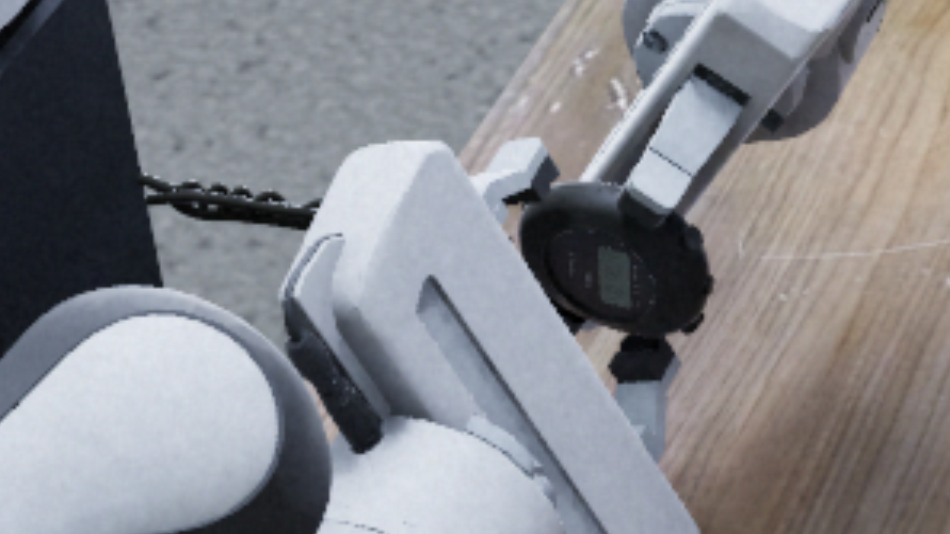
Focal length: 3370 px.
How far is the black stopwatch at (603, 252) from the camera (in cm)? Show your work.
Real size ≈ 7.2 cm
Opposite edges: (518, 224), (712, 289)
Size in the image = √((712 − 518)² + (289 − 224)²) = 205 px
Depth = focal length × real size / size in the image = 3370 × 7.2 / 205 = 118.4 cm
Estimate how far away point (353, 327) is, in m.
1.057
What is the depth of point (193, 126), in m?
2.895
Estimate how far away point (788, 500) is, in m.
1.399
